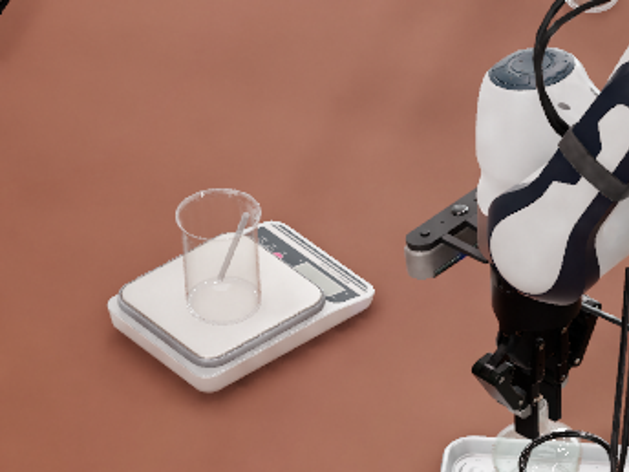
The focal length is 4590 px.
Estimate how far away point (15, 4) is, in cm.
444.0
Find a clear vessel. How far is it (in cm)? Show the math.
Pixel: (214, 288)
Endpoints: (218, 188), (218, 325)
Apparent size = 325 - 188 = 137 px
Real size ≈ 11.8 cm
Depth = focal length * real size / apparent size = 4590 * 11.8 / 137 = 395.3 cm
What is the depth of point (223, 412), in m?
3.963
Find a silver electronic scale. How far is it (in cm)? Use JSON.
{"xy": [319, 288], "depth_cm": 403.7}
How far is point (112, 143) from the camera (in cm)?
426.5
